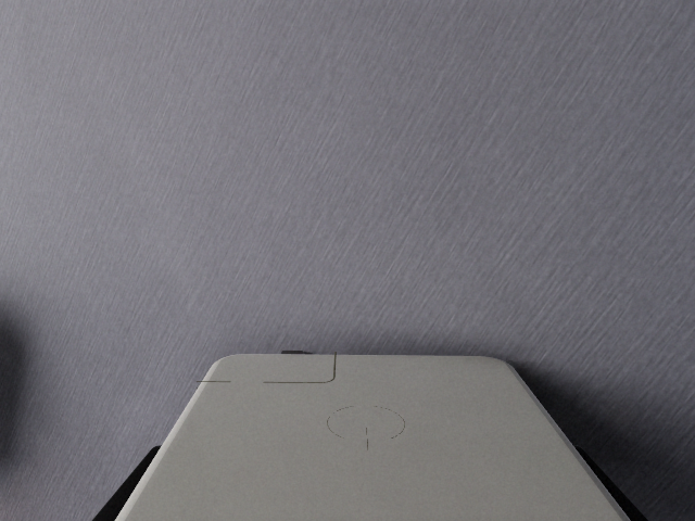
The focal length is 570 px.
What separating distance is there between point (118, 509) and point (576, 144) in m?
0.117

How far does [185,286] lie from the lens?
169 millimetres

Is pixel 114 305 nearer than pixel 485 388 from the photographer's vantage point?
No

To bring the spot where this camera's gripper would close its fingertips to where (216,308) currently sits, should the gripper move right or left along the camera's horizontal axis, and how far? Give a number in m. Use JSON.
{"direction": "left", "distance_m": 0.042}

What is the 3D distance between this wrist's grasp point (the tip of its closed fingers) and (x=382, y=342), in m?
0.044

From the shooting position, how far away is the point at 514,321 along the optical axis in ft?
0.458

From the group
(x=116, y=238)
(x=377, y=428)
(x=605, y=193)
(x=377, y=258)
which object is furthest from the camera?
(x=116, y=238)

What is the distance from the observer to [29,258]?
0.187 m

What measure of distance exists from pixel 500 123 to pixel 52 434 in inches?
7.05

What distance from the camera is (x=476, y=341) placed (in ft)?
0.471

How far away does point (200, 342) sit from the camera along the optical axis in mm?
171

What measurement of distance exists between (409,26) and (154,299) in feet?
0.352

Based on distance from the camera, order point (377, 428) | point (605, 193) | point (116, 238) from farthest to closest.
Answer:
point (116, 238) > point (605, 193) > point (377, 428)

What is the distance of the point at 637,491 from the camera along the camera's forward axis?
13.7cm

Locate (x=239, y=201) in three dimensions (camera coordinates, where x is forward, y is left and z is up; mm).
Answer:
(158, 30, 17)

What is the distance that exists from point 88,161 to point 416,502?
5.61 inches

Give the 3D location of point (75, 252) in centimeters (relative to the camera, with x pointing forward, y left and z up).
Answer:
(18.0, 8.7, 0.3)

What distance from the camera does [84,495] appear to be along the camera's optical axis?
7.79 inches

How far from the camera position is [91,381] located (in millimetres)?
188

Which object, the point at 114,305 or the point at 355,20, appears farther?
the point at 114,305

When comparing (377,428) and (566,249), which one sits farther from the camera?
(566,249)

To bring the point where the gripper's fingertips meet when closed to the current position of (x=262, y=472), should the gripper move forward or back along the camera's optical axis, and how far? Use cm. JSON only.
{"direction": "back", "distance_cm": 2.3}

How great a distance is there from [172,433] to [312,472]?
2.9 centimetres

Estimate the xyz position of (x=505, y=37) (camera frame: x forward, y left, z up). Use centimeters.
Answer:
(12.9, -3.6, 5.1)

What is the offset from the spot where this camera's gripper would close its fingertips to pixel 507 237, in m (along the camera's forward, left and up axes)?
(0.024, -0.035, 0.045)

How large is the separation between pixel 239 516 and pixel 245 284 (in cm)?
9.0

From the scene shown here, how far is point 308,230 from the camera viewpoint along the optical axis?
153 millimetres
